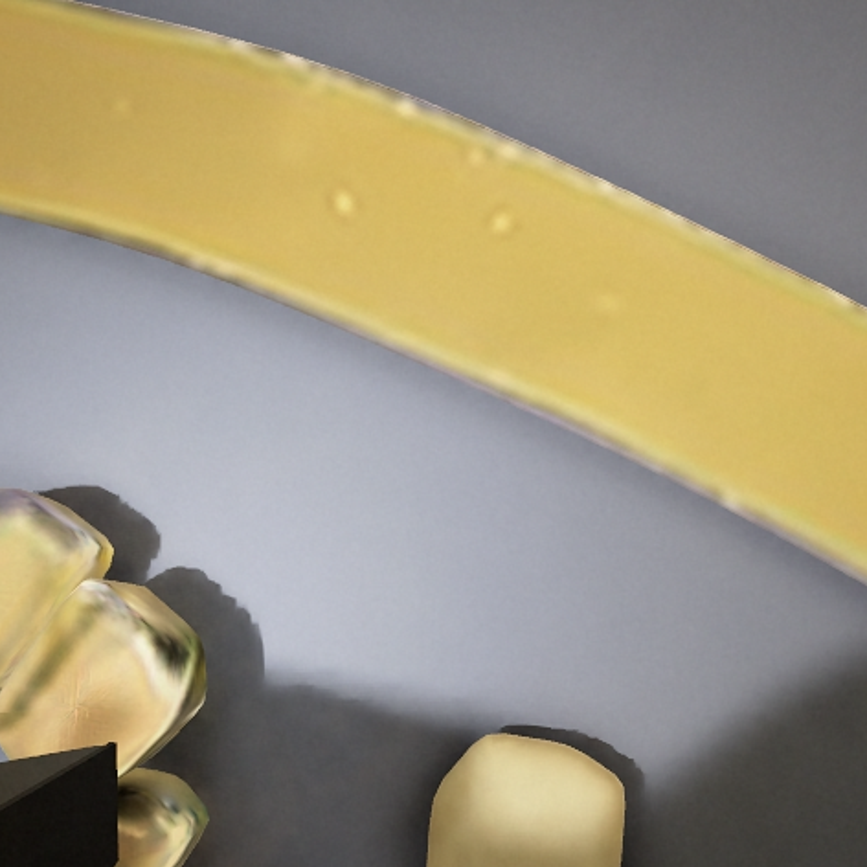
The yellow dough strip at (182, 162) appears at a camera distance of 149 mm.
In the tool frame, the surface at (386, 155) is offset from the fingertips by 16 mm left, 64 mm up and 49 mm forward.
The yellow dough strip at (182, 162) is positioned to the gripper's left.
